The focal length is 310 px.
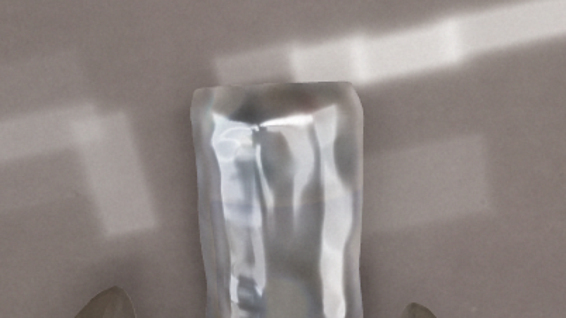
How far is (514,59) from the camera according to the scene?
4.74 inches

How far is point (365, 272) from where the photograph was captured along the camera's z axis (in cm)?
13.7

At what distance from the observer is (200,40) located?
120mm

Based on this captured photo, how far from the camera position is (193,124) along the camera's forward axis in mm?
88

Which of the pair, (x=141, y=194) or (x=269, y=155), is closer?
(x=269, y=155)

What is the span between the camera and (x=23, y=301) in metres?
0.14

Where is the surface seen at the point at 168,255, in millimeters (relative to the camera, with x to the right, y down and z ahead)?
(-49, 41, 136)

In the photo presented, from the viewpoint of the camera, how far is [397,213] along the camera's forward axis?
5.21 inches

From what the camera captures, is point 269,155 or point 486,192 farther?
point 486,192

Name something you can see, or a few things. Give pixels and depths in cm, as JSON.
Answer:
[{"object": "silver drink can", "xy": [282, 211], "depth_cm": 7.7}]

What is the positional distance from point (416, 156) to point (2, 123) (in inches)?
6.61

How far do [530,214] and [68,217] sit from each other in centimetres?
19.4

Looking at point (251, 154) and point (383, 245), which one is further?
point (383, 245)

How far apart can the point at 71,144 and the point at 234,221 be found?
0.09 m

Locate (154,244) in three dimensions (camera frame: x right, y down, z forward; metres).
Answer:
(-0.055, 0.036, 0.135)

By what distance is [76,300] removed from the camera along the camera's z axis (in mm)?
140

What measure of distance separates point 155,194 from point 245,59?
0.219 ft

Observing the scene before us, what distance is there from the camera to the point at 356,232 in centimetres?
9.0
